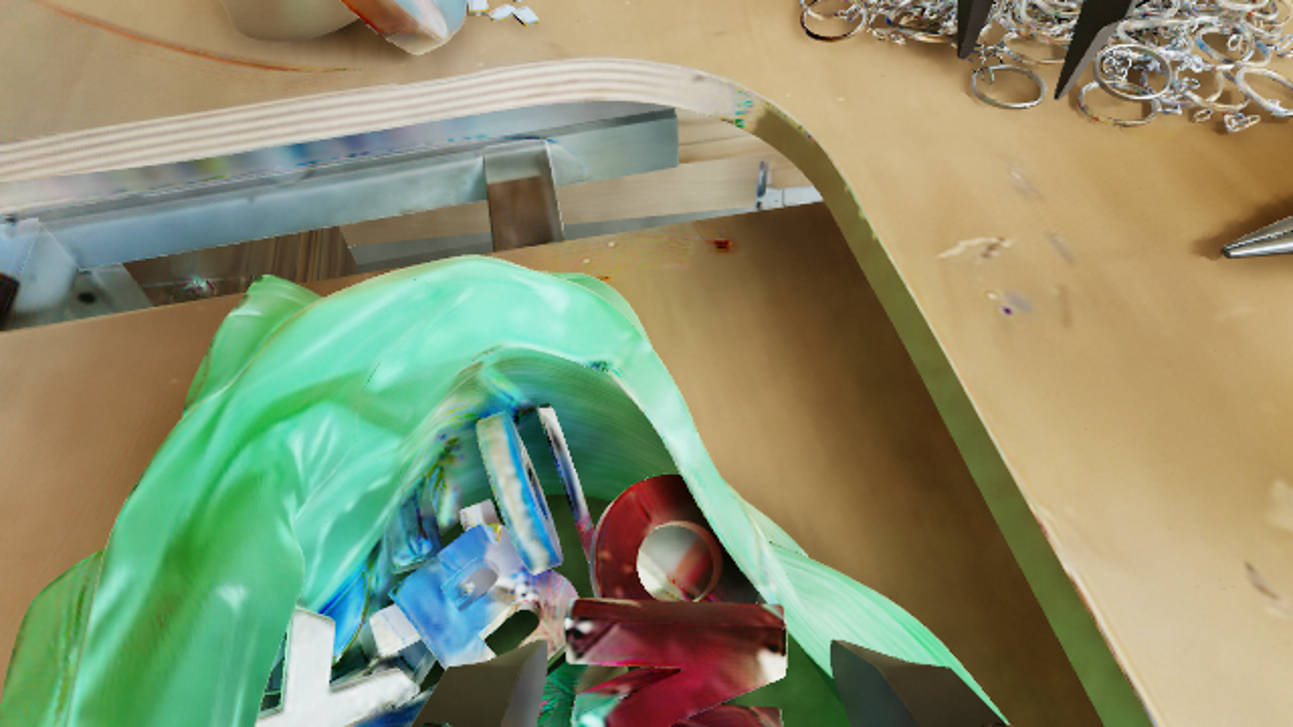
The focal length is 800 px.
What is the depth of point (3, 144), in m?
0.29
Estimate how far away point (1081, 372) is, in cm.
20.1
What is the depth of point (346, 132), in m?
0.31
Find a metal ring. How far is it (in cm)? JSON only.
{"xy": [1245, 87], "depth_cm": 25.7}
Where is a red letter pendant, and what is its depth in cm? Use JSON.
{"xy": [693, 681], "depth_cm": 17.6}
